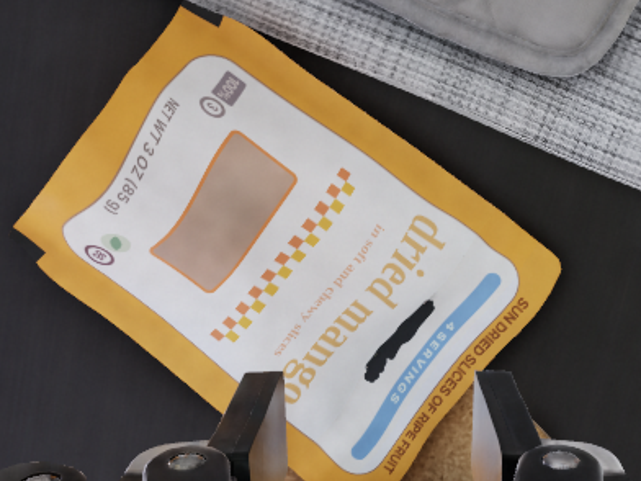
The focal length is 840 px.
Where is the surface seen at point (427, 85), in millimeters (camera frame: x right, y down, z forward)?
(46, -65, 359)

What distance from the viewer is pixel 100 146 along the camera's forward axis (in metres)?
0.312

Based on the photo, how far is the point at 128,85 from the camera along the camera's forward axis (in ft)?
1.037

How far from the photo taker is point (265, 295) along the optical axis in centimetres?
33.9

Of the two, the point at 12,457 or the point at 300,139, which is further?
the point at 12,457

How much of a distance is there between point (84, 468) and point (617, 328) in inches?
9.99

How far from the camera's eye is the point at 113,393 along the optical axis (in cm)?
38.7

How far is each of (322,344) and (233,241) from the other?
0.061m

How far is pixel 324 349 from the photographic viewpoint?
35.7 cm

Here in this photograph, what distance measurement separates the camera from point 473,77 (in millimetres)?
357

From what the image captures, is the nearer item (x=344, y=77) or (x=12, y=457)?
(x=344, y=77)

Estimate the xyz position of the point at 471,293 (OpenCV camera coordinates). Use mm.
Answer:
(66, 23, 362)

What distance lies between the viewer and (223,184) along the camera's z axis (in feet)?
1.068

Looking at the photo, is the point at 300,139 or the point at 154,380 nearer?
the point at 300,139

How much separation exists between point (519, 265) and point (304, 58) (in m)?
0.127

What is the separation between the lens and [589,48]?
344mm

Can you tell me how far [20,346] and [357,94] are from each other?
188 mm

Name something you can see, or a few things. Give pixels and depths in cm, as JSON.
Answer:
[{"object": "dried mango package", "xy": [205, 252], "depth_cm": 33.1}]
